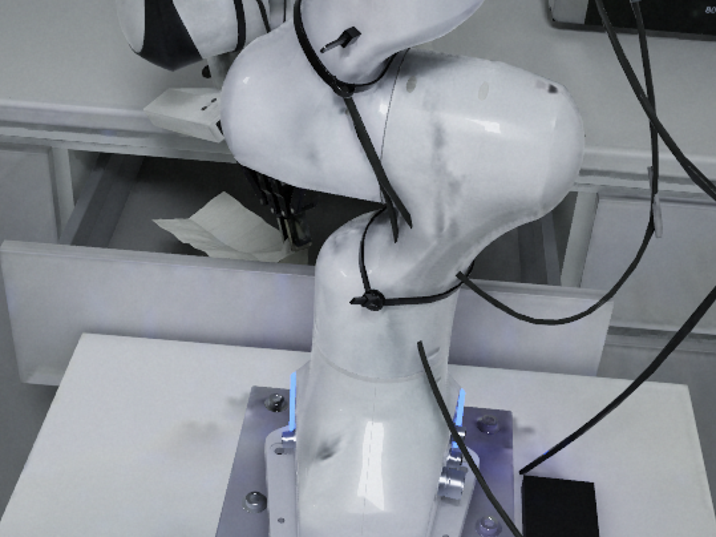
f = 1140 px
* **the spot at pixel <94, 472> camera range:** 1011 mm
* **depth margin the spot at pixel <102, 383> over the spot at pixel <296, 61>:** 367 mm
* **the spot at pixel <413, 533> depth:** 876 mm
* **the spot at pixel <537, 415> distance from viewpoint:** 1089 mm
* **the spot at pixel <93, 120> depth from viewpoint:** 1215 mm
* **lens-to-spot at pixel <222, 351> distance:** 1144 mm
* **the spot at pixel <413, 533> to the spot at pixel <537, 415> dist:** 256 mm
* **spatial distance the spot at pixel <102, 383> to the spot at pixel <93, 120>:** 293 mm
